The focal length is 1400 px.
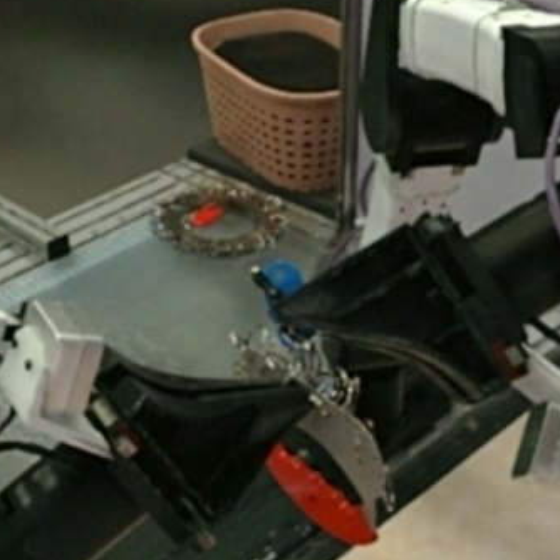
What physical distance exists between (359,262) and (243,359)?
110 millimetres

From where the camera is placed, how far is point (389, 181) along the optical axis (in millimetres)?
1038

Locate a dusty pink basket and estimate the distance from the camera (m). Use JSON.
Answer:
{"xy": [277, 103], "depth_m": 1.661}

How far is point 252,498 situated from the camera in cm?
122.4

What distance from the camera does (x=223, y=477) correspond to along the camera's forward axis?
0.745 meters

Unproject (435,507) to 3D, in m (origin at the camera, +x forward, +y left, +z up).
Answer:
(1.216, -0.133, -0.194)

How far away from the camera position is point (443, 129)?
3.267 feet

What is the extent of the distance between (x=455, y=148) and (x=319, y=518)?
0.356m

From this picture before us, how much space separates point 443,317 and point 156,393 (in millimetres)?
162

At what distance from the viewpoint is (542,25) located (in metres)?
0.791

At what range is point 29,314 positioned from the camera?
65.4 cm

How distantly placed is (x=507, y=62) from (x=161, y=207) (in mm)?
955

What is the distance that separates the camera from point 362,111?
3.390 feet

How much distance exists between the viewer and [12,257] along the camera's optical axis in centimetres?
158.2

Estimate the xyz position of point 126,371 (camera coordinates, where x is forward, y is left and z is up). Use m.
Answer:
(0.700, 0.077, -0.046)
